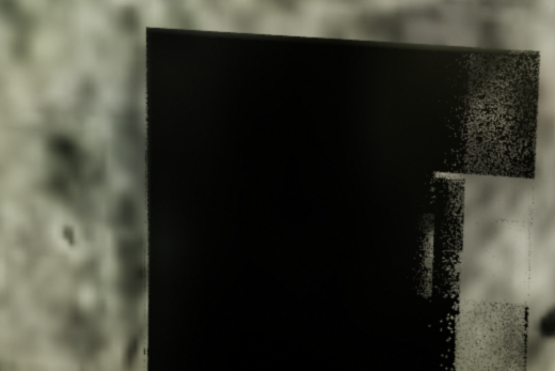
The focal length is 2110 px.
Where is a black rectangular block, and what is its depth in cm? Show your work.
Pixel: (235, 244)
Edges: (147, 198), (464, 204)
Size in pixels = √((464 − 147)² + (204 − 198)²) = 317 px
Physical size ≈ 5.7 cm
Depth = focal length × physical size / size in pixels = 2110 × 5.7 / 317 = 37.9 cm
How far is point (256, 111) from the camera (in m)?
0.37
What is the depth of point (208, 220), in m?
0.38
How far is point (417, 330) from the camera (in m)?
0.37
